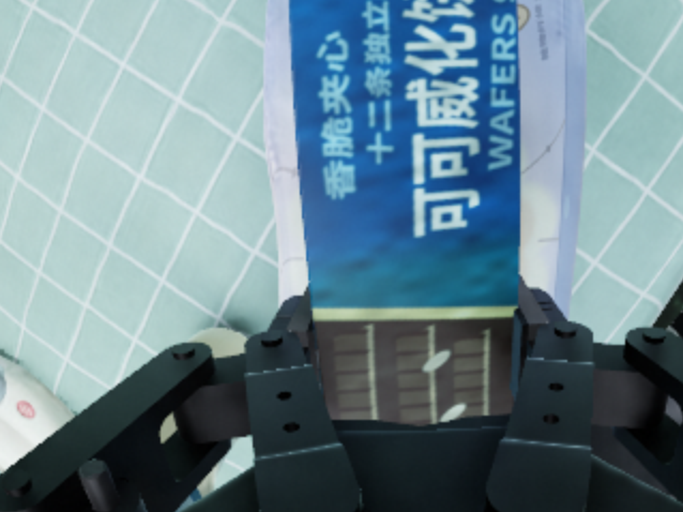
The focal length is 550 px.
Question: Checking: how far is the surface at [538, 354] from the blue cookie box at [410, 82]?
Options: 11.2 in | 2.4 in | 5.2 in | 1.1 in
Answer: 2.4 in

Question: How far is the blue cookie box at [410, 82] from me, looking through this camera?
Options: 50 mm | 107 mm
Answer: 107 mm

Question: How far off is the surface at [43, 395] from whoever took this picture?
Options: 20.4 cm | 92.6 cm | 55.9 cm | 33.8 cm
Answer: 33.8 cm

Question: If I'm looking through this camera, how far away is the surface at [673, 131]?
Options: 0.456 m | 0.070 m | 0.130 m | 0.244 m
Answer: 0.244 m

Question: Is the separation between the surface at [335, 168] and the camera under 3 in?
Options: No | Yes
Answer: No

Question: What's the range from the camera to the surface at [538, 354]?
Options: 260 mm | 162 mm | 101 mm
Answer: 101 mm

